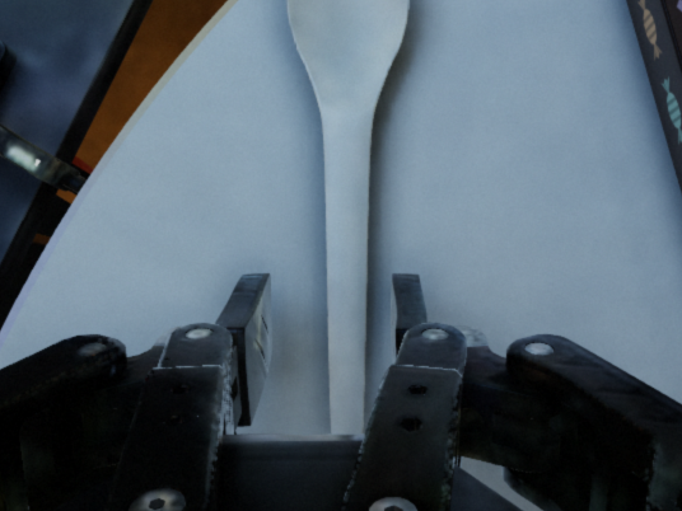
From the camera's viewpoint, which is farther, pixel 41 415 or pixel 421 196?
pixel 421 196

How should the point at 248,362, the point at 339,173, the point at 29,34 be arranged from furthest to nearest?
the point at 29,34 > the point at 339,173 > the point at 248,362

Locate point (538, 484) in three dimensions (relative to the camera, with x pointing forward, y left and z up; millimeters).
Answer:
(126, -35, -41)

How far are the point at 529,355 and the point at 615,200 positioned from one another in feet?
0.282

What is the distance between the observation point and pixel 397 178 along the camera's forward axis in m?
0.196

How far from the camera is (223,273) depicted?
19.6 cm

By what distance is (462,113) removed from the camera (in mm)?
196

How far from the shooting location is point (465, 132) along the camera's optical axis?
19.6cm

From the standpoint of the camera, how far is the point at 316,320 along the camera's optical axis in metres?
0.193

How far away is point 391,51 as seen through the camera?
191 millimetres

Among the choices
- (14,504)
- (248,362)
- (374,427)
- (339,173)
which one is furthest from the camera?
(339,173)

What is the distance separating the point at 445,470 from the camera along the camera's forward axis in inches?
3.38

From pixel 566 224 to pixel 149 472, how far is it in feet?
0.459

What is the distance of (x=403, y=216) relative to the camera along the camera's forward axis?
0.194m

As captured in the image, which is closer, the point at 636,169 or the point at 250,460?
the point at 250,460

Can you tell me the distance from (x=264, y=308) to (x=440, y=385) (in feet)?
0.220

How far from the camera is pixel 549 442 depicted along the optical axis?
0.421 ft

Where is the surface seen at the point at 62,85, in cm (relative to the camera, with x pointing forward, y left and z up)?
(38.2, 14.9, 9.2)

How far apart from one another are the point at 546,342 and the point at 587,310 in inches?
2.62

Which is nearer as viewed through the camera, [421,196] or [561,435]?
[561,435]

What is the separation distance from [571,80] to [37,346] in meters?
0.165

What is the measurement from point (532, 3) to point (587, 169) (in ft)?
0.168

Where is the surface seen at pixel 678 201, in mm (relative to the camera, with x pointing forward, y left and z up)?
(190, -93, 15)
